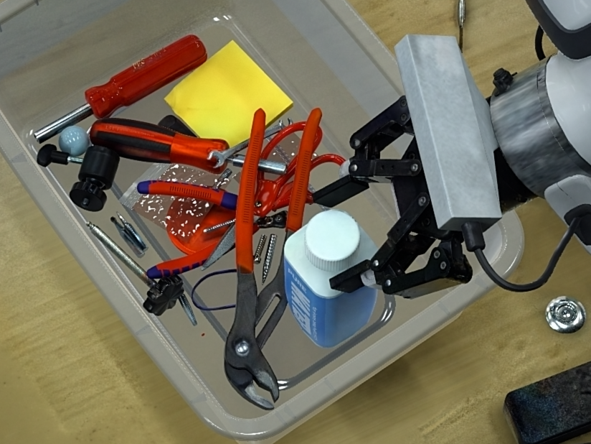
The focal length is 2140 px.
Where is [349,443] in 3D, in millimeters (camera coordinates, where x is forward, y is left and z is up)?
(1624, -41, -168)

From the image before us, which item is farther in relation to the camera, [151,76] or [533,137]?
[151,76]

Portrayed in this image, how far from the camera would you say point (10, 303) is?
5.488 ft

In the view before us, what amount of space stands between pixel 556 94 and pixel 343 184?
20.4 cm

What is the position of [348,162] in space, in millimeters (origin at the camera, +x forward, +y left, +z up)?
(1522, -38, 42)

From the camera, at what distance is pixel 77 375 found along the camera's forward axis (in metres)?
1.65

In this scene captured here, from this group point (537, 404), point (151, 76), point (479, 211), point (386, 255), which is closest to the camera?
point (479, 211)

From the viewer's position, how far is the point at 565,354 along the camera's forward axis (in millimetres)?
1653

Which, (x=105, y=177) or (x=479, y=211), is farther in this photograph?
(x=105, y=177)

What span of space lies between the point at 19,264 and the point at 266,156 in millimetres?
213

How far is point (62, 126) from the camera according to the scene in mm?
1713

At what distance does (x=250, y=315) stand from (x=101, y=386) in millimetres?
127

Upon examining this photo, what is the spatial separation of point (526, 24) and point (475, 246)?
0.48 meters

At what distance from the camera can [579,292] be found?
5.492 ft

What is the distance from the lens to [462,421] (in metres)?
1.63

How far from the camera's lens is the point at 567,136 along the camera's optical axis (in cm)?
137.0

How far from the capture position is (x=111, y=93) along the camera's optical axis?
5.637 feet
